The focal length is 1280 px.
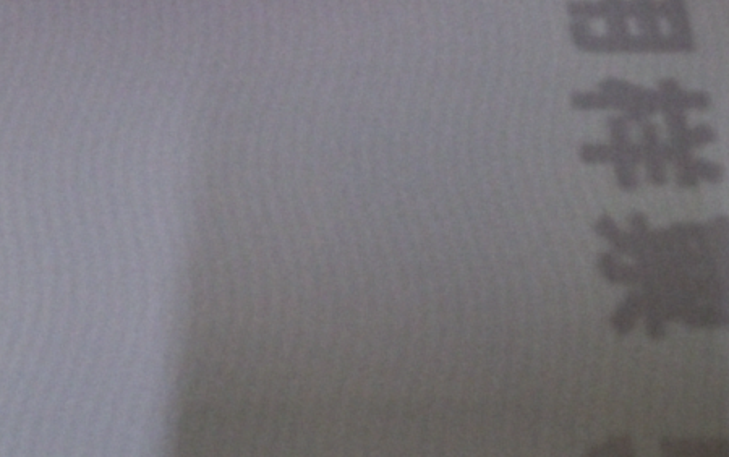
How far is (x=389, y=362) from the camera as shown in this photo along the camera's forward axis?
0.064 meters

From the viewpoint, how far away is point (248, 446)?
61 mm

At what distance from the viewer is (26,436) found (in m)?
0.061

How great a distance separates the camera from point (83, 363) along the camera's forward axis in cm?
6.3

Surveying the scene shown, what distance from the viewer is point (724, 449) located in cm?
6.2

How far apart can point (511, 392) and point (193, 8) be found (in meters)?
0.030

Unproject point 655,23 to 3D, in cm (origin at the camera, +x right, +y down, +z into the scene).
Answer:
(1.7, -1.2, 7.7)

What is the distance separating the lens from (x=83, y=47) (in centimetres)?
7.4

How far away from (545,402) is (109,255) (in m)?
0.024

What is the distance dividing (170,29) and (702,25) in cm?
3.1

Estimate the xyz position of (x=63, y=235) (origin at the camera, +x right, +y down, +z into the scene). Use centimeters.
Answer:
(-1.6, 0.0, 6.7)

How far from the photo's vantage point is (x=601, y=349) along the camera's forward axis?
0.213ft

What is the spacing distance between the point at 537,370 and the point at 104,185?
25mm

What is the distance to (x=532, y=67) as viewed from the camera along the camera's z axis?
0.074 metres

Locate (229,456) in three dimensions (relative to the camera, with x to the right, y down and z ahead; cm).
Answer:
(-0.6, 1.1, 6.1)

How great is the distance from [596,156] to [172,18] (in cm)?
2.6

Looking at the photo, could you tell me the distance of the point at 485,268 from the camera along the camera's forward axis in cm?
6.7
